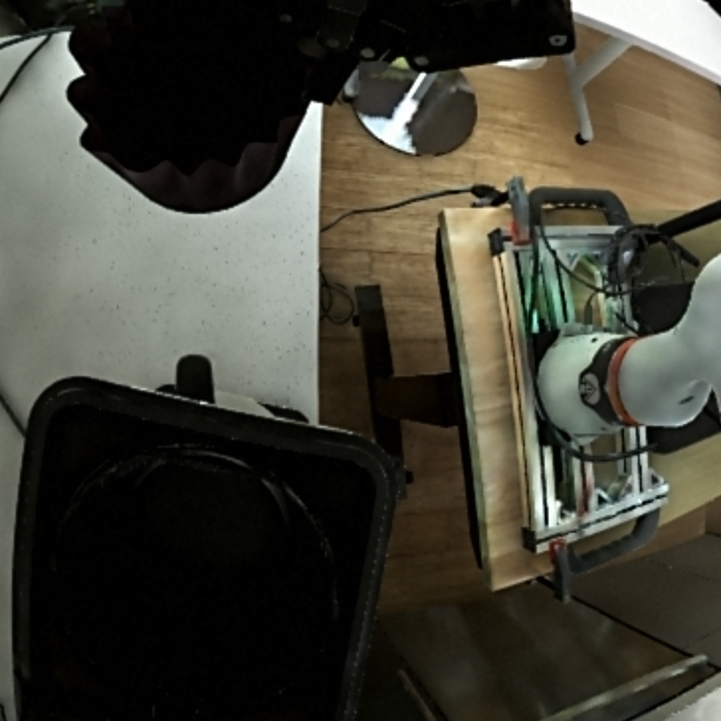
> Is the black coffee machine component located at x=234, y=575 at a shallower depth than the paper filter located at x=179, y=64?
no
> Which is at a greater distance from the camera, the spot at x=401, y=628 or the spot at x=349, y=149?
spot at x=349, y=149
> depth of the spot at x=454, y=692
I need it in cm.
92.9
> The spot at x=438, y=515 is how far from the camera, in cm?
155.1
> Depth reading at the spot at x=434, y=676, in cm?
100.4
> Give the depth of the spot at x=674, y=646 relative to the camera. I need it in cm.
93.5
